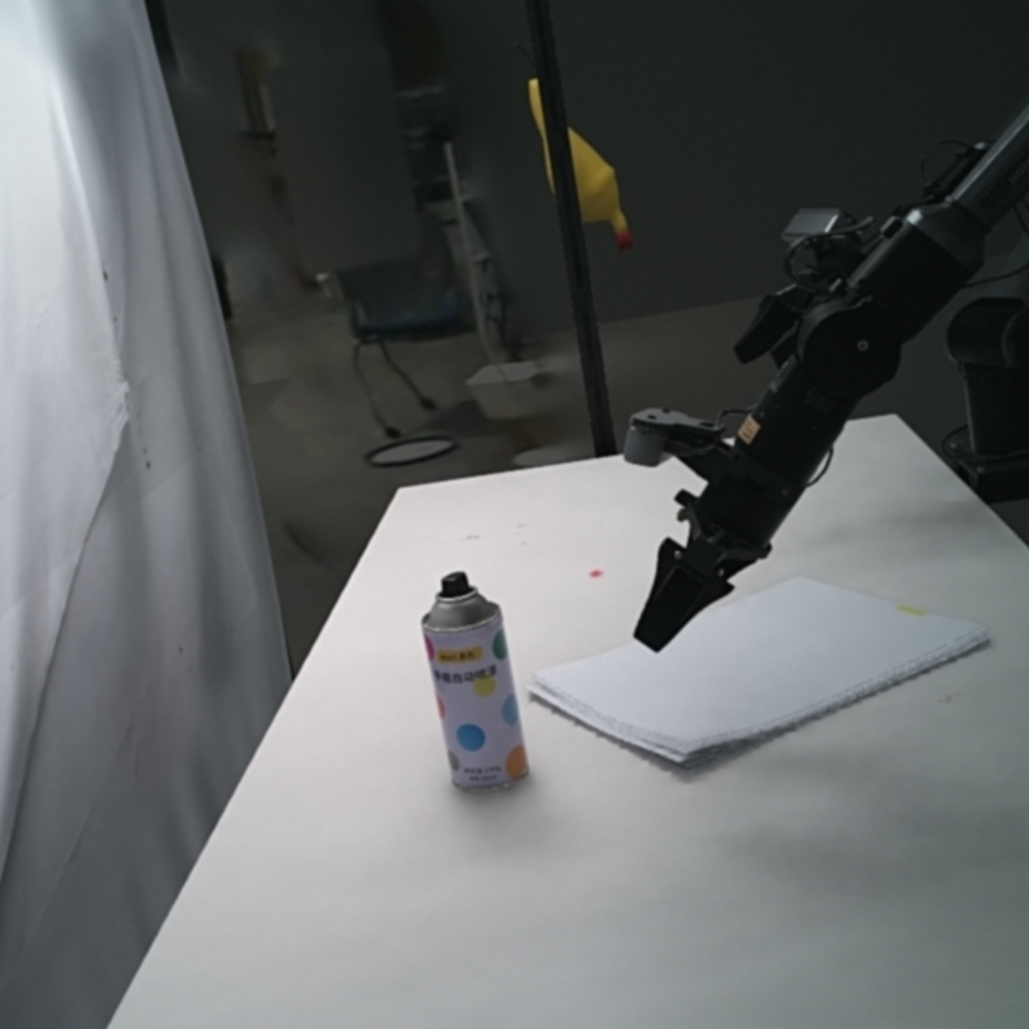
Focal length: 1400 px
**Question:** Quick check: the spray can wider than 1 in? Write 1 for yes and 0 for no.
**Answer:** 1

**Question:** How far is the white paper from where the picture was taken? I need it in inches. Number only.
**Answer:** 45

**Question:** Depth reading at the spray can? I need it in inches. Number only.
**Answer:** 40

